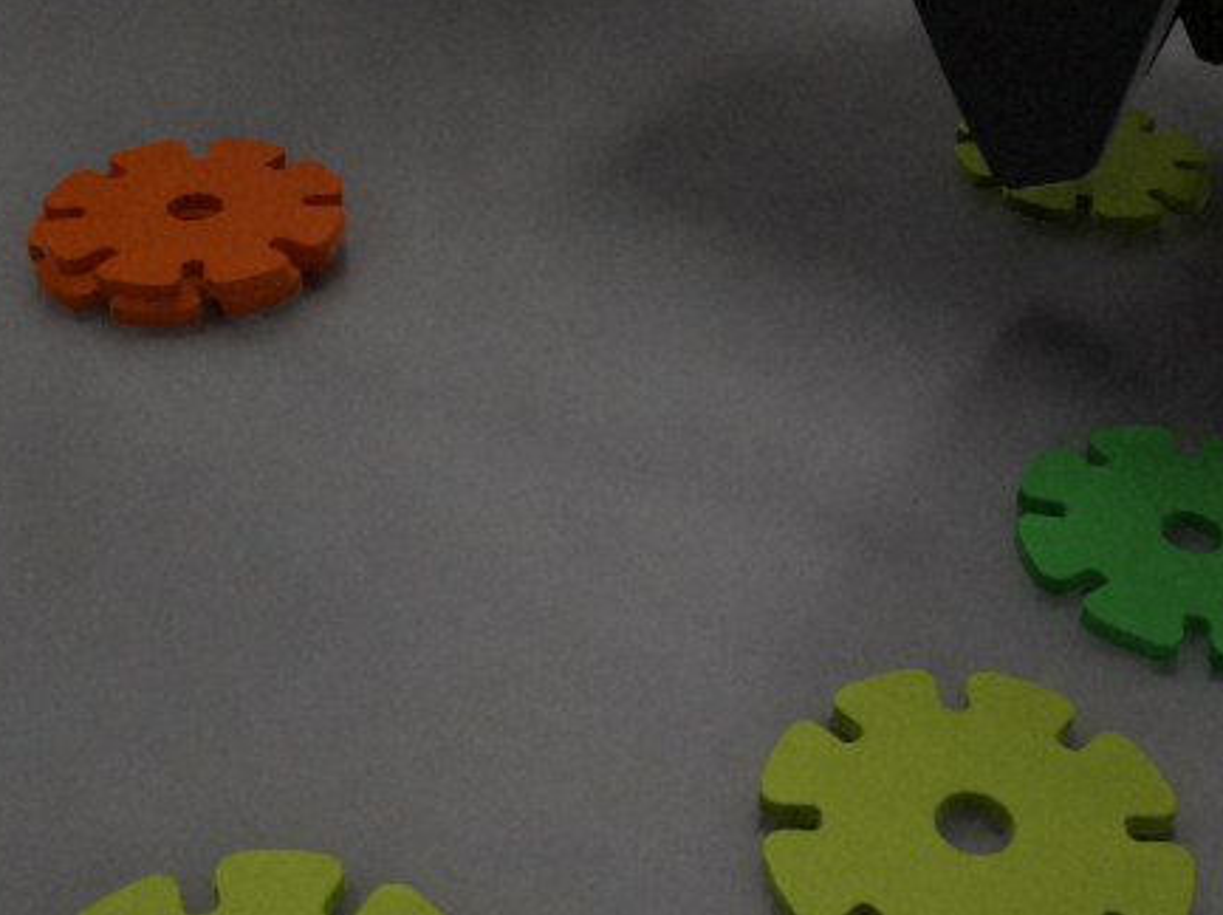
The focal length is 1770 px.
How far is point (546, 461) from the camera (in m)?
0.166
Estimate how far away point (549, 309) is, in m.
0.188
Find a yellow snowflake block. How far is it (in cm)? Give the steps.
Position in the image: (1066, 890)
Edges: (763, 843), (1191, 856)
Apparent span = sqrt((1191 - 763)**2 + (856 - 843)**2) = 428 px
Real span ~ 3.1 cm
Distance = focal length * real span / apparent span = 1770 * 3.1 / 428 = 12.8 cm
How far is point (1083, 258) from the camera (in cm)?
20.4
